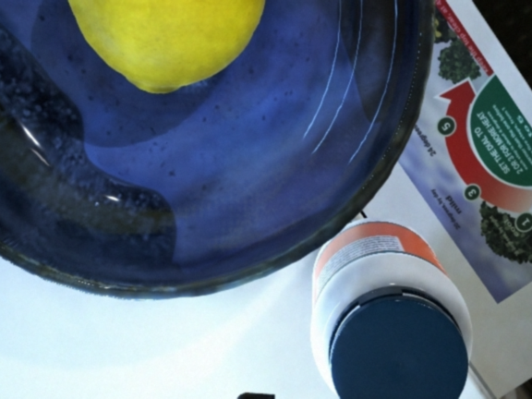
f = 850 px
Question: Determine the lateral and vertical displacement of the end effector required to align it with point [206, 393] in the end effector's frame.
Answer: 8.0 cm to the left and 6.4 cm down

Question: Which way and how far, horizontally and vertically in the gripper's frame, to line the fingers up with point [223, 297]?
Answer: 7.1 cm to the left and 2.3 cm down

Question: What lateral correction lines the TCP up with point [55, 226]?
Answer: 12.6 cm to the left

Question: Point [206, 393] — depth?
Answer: About 35.4 cm

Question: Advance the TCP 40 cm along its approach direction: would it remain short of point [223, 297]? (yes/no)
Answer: No

